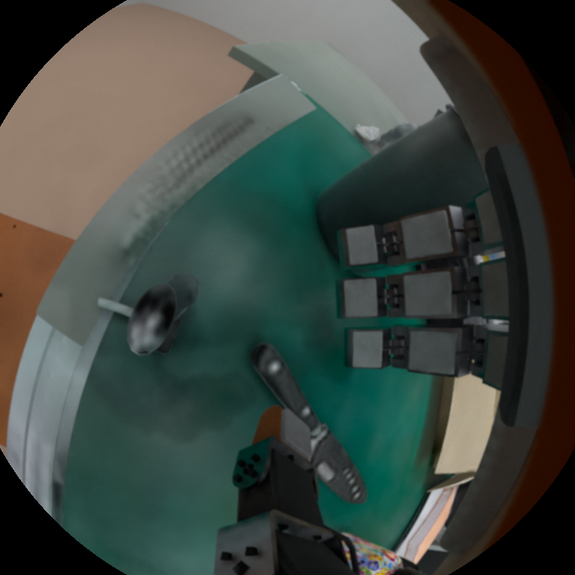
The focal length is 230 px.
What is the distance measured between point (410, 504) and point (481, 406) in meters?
0.250

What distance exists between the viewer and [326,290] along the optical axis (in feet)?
0.743

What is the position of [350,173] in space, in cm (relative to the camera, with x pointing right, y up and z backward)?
(6.5, 11.9, -21.1)

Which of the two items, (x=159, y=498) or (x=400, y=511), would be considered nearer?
(x=159, y=498)

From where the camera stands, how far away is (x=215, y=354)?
0.148 m

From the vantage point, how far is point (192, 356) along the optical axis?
13.8 centimetres

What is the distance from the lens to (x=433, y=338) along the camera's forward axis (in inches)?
4.66

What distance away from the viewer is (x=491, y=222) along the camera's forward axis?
7.8 centimetres

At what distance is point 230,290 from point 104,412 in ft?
0.417

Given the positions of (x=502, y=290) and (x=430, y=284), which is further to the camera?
(x=430, y=284)

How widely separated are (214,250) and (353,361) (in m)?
0.132

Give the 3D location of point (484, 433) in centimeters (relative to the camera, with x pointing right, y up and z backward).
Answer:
(37.6, -27.9, -25.2)

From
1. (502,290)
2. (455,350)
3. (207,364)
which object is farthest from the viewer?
(207,364)

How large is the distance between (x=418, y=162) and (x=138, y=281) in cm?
22.3

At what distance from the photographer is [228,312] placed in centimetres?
16.2

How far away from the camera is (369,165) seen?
185 mm

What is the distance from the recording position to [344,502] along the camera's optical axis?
17.7cm

